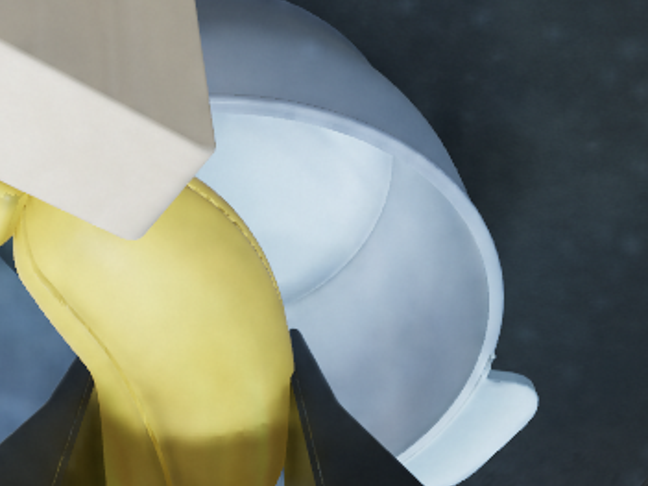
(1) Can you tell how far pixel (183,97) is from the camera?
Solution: 0.118 meters or so.
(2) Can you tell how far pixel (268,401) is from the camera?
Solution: 0.193 meters or so.
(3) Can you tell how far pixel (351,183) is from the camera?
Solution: 0.280 meters or so.
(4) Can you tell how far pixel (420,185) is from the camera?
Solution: 0.266 meters or so.
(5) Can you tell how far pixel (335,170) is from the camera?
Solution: 0.277 meters or so.
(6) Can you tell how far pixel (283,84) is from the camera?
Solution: 0.204 meters or so.
